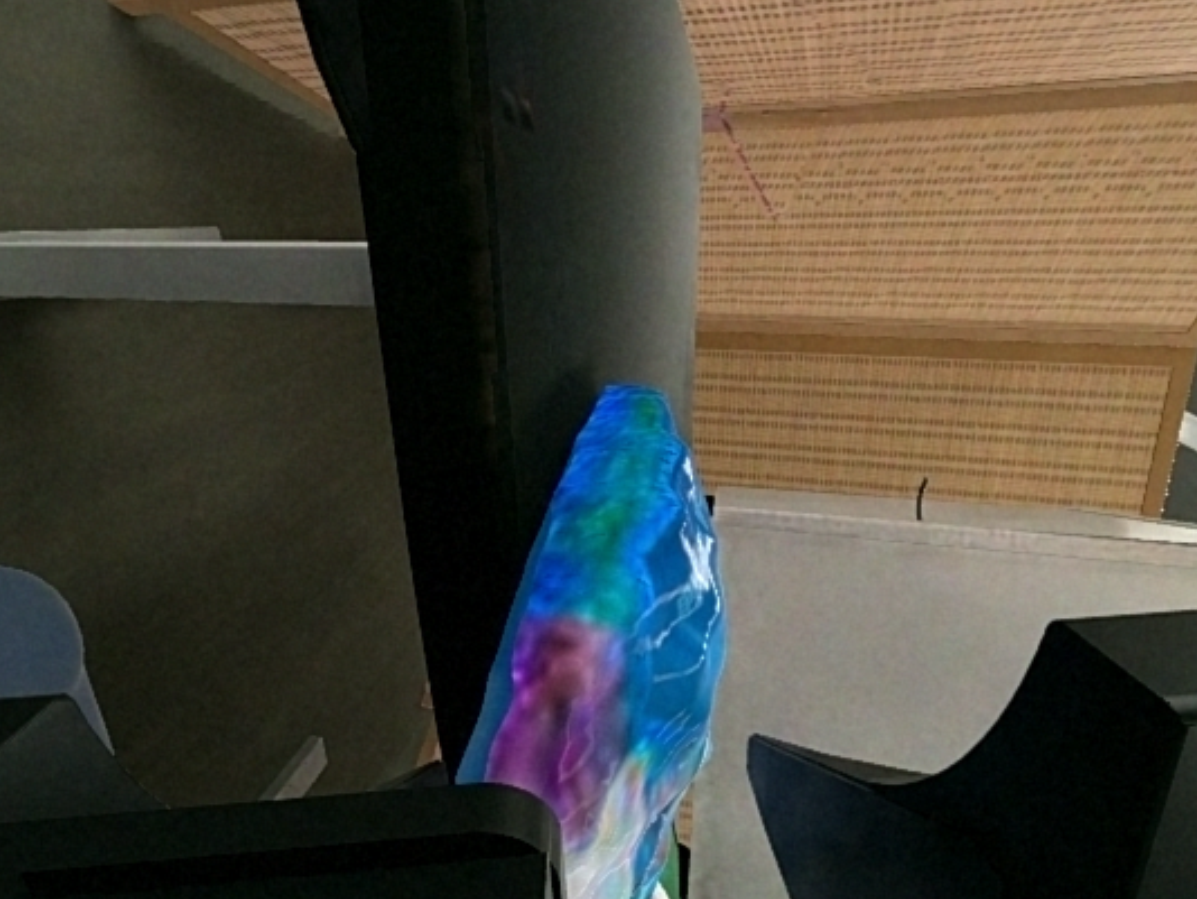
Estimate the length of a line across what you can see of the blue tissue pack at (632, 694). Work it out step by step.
True size ≈ 5.2 cm
Endpoints: (497, 649), (710, 720)
Apparent size = √((710 − 497)² + (720 − 649)²) = 225 px
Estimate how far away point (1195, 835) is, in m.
0.042
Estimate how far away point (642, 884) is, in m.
0.140
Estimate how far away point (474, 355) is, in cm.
11.3
